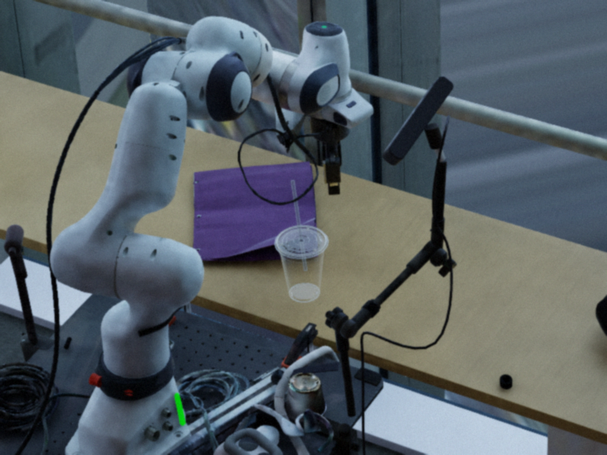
How much is the distance from the grey cable coil seen at <186, 394> to the white tube seen at <279, 393>?
=> 0.17 m
From the camera, how far is the spot at <188, 368>?
=> 4.09 m
how about the white tube seen at <279, 393>, is it farther than 2 m from the camera
Write 1 for yes and 0 for no.
=> 1
Could you tell me how far apart the clear plastic cup seen at <299, 287> and the spot at <375, 95> really are?
=> 0.49 m
Tell me how far it is between the spot at <196, 228> and the spot at <592, 444>.
=> 0.93 m
Depth estimate for the clear plastic cup seen at <299, 287>, please.
=> 4.22 m
